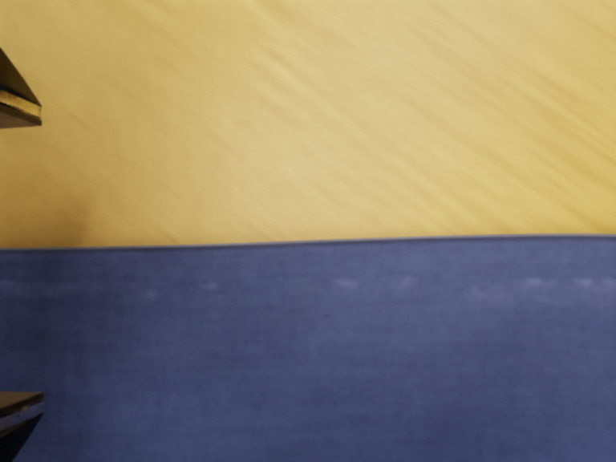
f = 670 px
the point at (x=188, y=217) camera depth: 194 millimetres
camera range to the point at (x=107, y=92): 200 millimetres
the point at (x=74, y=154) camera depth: 200 millimetres
